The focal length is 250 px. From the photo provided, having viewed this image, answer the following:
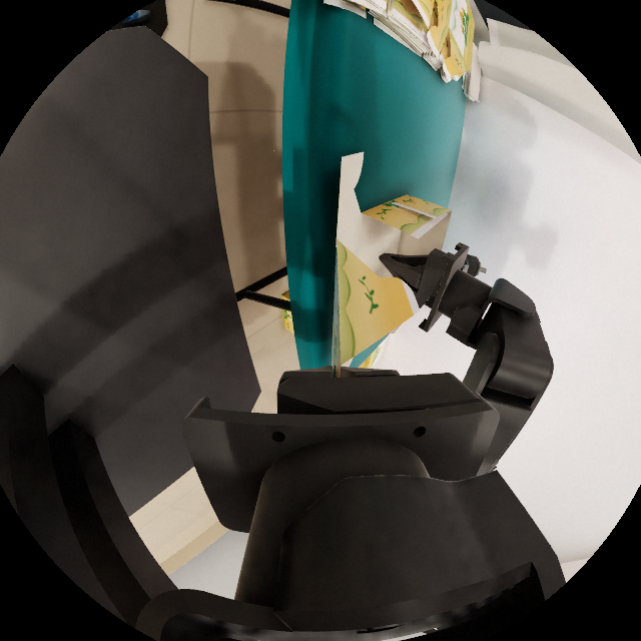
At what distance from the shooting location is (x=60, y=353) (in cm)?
13.7

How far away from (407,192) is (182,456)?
549 millimetres

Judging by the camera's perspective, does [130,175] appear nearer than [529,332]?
Yes

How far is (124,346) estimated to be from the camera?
0.652 ft

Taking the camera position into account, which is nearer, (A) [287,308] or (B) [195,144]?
(B) [195,144]

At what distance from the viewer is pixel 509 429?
0.17m

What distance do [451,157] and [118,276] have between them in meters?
0.59

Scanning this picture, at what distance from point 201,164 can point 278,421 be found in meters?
0.23

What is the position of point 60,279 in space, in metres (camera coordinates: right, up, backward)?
(-0.214, 0.033, -0.121)

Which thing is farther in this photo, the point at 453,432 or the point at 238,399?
the point at 238,399

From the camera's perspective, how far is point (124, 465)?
0.783ft

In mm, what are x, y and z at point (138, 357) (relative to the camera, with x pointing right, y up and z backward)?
(-198, -40, -218)

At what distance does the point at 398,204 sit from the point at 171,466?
1.721 feet

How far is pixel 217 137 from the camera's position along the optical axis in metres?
0.36

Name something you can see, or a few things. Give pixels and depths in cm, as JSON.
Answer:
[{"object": "partly folded box", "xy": [365, 277], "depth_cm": 15.9}, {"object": "flat yellow packaging", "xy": [448, 71], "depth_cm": 18.1}]

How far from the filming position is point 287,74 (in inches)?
4.79

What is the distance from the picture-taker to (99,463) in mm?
162

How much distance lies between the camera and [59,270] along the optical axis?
0.386 feet
